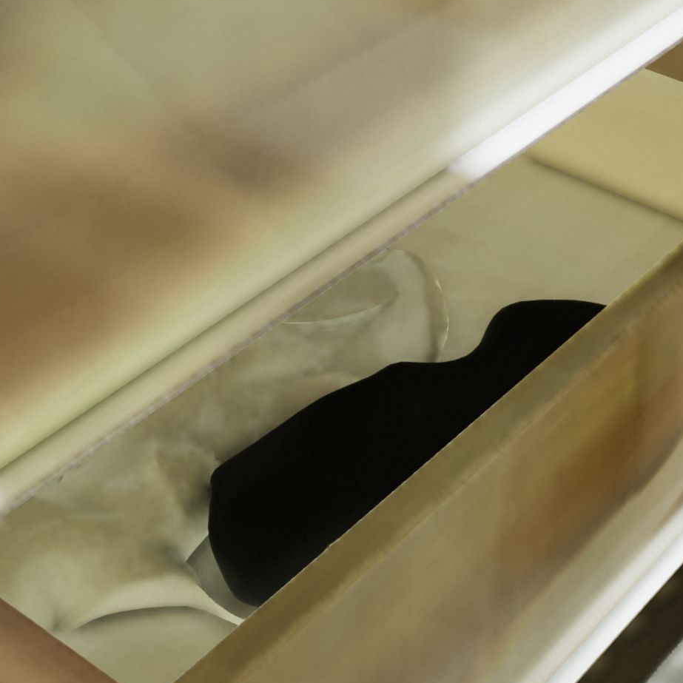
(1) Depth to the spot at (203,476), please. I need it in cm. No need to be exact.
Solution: 57 cm.
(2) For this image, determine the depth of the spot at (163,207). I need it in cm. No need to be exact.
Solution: 25 cm.
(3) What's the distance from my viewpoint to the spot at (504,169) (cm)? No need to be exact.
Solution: 78 cm.
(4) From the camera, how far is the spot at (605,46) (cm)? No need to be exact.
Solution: 36 cm.
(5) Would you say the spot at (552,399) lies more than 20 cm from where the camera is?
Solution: Yes.
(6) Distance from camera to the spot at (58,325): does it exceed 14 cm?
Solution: Yes.
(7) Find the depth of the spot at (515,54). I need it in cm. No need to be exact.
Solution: 33 cm.
